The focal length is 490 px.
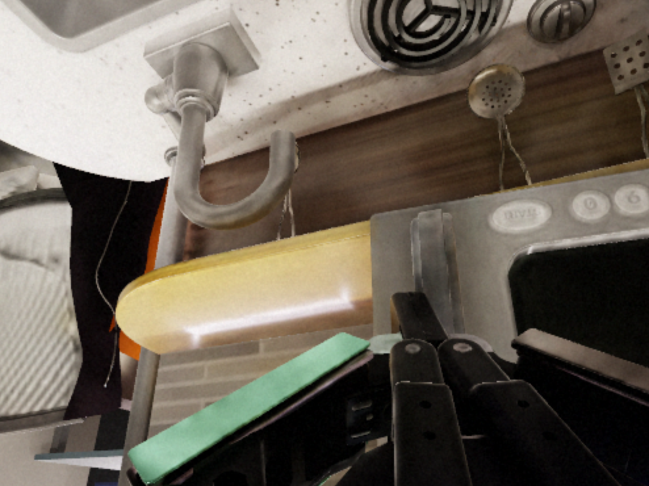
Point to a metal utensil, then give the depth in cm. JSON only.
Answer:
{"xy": [476, 99], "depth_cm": 41.4}

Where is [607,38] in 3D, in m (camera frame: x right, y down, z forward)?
(0.252, -0.180, 0.447)

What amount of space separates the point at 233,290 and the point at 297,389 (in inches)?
9.51

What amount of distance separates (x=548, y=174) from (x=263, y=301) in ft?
0.865

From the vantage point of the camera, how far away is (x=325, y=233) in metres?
0.280

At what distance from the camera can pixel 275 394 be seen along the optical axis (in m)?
0.096

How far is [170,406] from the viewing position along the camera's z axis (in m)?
0.426

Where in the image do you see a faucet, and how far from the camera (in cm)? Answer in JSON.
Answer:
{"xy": [185, 197], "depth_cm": 37.2}

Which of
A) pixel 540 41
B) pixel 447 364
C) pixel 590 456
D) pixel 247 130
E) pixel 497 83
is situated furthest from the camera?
pixel 247 130

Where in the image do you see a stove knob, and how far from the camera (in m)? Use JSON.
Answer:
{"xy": [564, 24], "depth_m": 0.412}

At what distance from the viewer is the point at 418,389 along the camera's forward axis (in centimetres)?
9.6

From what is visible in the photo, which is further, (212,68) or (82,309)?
(82,309)

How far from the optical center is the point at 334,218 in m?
0.485

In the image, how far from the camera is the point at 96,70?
0.485m

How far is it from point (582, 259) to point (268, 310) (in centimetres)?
22.3

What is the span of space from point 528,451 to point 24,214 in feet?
3.259

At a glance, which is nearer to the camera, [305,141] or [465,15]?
[465,15]

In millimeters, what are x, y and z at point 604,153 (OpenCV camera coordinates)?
(231, -73, 406)

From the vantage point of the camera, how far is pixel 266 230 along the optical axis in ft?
1.684

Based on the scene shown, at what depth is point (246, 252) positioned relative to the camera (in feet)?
0.972
